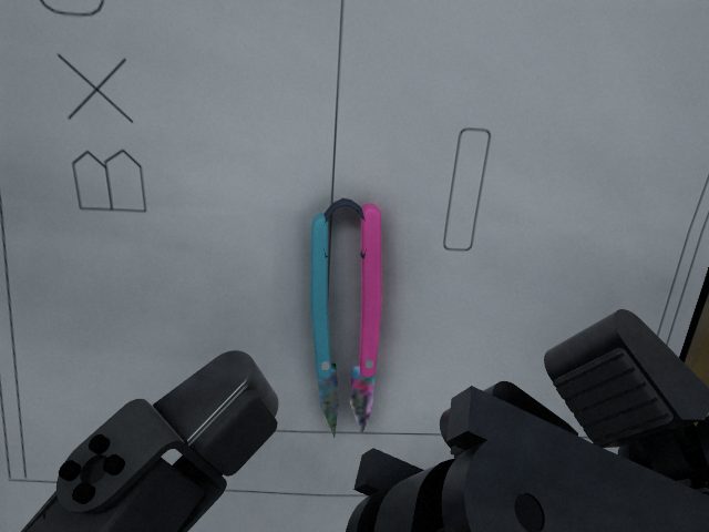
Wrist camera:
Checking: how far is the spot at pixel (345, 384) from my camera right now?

Its depth is about 191 mm.

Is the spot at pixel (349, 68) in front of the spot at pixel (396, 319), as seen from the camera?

Yes

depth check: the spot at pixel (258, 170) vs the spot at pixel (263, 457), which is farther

Probably the spot at pixel (263, 457).

